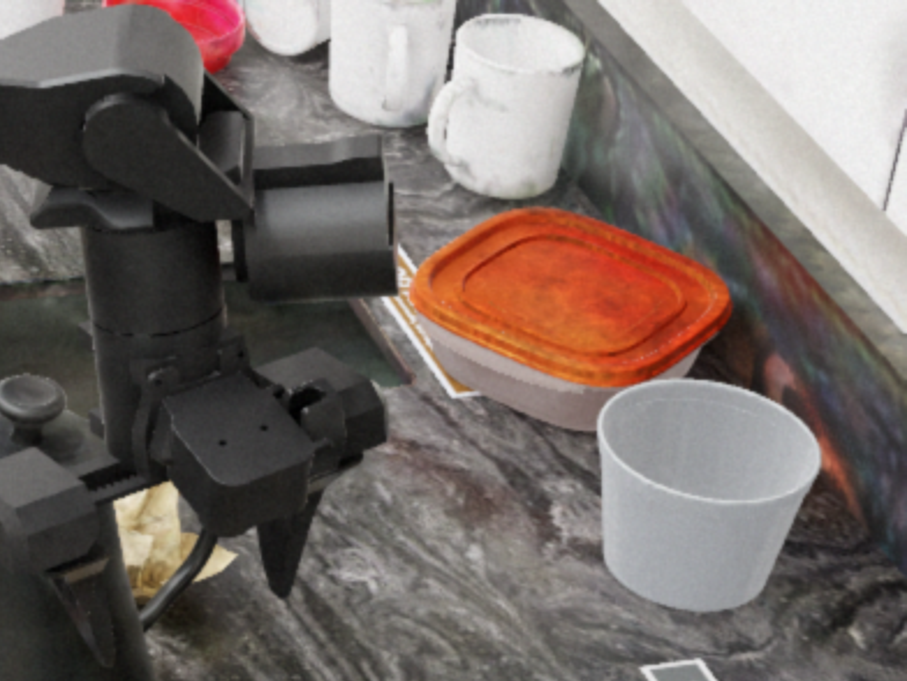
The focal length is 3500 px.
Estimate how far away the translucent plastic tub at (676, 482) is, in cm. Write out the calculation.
Real size ≈ 10.4 cm
Edge pixels: (601, 495), (804, 495)
Apparent size = 804 - 601 = 203 px
Distance from the camera = focal length · real size / apparent size = 3500 · 10.4 / 203 = 179.3 cm
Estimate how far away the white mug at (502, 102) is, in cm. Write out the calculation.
Real size ≈ 11.4 cm
Edge pixels: (482, 194), (522, 16)
Apparent size = √((522 - 482)² + (194 - 16)²) = 182 px
Distance from the camera = focal length · real size / apparent size = 3500 · 11.4 / 182 = 219.2 cm
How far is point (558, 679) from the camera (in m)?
1.750
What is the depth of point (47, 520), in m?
1.439
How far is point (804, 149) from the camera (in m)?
1.954
